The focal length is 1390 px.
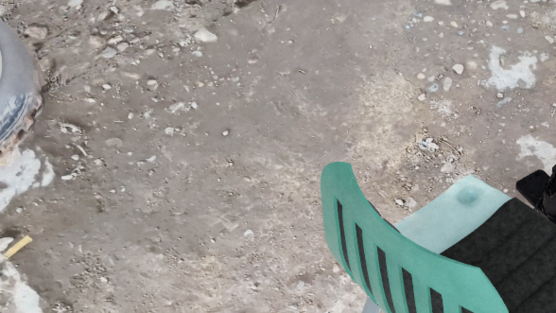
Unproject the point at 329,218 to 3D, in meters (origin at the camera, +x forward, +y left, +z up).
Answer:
(2.205, -0.082, -0.099)

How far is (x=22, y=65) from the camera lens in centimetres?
299.9

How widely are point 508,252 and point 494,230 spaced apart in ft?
0.179

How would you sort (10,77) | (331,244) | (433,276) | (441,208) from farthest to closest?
1. (10,77)
2. (441,208)
3. (331,244)
4. (433,276)

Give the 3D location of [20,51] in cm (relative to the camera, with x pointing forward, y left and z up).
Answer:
(302.6, 55.8, 22.7)

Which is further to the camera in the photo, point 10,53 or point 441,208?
point 10,53

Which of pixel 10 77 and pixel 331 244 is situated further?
pixel 10 77

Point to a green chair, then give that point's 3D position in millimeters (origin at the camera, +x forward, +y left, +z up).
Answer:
(505, 262), at (2350, -388, -180)

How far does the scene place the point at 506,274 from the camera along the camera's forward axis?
2339 millimetres

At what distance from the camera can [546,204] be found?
8.982ft

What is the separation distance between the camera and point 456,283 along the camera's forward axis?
193.3 cm

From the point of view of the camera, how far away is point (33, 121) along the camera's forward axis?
9.799ft

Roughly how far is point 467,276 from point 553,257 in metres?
0.477

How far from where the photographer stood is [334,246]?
226.7 cm

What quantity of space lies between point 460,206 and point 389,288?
365 mm

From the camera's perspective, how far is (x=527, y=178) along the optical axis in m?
2.818

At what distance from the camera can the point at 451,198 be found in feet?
8.066

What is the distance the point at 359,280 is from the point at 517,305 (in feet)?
0.907
